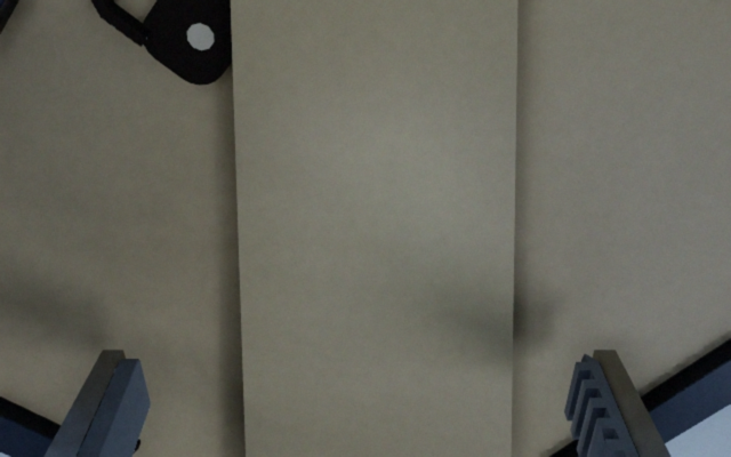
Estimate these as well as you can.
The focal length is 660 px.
**Question:** Work out how far pixel column 229, row 251 is from the camera's viewpoint. I need it in inches. Roughly is fine. Number only.
**Answer:** 4

**Question:** At what distance from the camera does pixel column 289, row 306 appear? I need it in inches. Roughly is fine. Number only.
**Answer:** 4

**Question:** What's the distance to pixel column 602, row 111 from the camera position? I need it in inches. Roughly is fine. Number only.
**Answer:** 4

**Question:** What's the 3D distance pixel column 229, row 251 to pixel column 509, row 248? I need it in inches. Roughly is fine. Number only.
**Answer:** 2

**Question:** depth from camera for pixel column 107, row 35
I need it in inches. Roughly is fine. Number only.
**Answer:** 4

